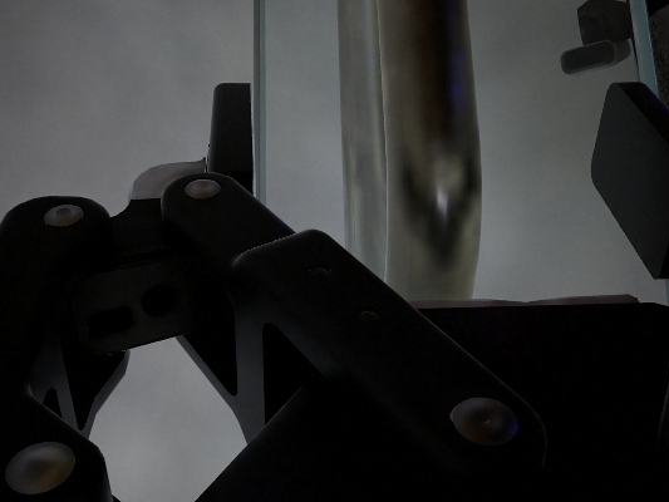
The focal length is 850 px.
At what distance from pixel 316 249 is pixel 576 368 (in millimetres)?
33

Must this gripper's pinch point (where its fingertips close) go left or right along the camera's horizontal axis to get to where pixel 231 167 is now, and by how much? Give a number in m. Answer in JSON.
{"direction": "left", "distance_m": 0.034}

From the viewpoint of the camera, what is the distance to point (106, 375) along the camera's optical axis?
12.2cm

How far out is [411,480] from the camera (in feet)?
0.265

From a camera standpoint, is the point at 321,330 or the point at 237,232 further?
the point at 237,232

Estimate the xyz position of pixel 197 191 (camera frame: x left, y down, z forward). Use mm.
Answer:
(19, -8, 119)

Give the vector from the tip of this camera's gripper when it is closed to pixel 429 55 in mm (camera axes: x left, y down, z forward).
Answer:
(0, -9, -8)

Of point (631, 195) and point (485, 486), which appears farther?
point (631, 195)

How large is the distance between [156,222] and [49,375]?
3.2cm

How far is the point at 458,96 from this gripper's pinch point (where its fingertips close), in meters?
0.011

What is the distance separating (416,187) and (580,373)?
72mm

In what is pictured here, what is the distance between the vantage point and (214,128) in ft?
0.465

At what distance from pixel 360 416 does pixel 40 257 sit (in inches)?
1.81

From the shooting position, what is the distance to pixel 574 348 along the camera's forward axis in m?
0.098

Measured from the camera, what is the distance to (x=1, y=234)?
110 mm

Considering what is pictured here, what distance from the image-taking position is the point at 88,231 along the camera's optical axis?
0.111m

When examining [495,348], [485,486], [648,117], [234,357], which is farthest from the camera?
[648,117]

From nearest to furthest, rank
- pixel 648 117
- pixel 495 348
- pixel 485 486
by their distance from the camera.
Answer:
pixel 485 486 → pixel 495 348 → pixel 648 117

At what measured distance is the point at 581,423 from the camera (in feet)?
0.288

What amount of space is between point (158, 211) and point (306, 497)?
0.195ft

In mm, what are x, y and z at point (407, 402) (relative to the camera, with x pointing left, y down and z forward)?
(-7, 14, 81)

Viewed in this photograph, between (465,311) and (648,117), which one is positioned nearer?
(465,311)

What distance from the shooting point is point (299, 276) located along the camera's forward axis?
97 mm

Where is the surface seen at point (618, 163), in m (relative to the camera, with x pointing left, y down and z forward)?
(-0.054, -0.017, 0.161)

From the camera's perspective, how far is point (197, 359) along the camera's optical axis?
126 millimetres
